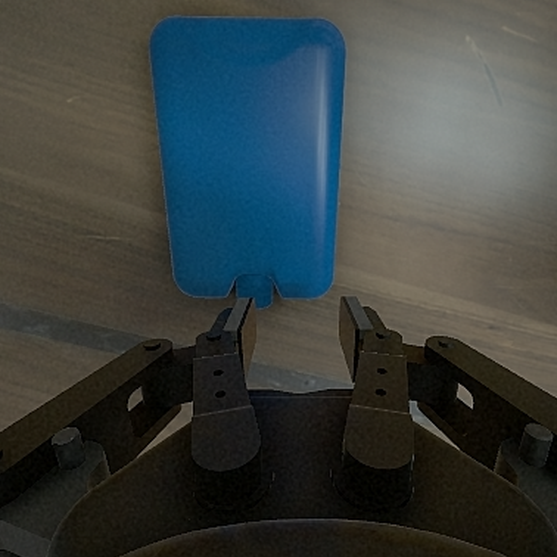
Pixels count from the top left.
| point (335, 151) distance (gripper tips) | 3.3 in |
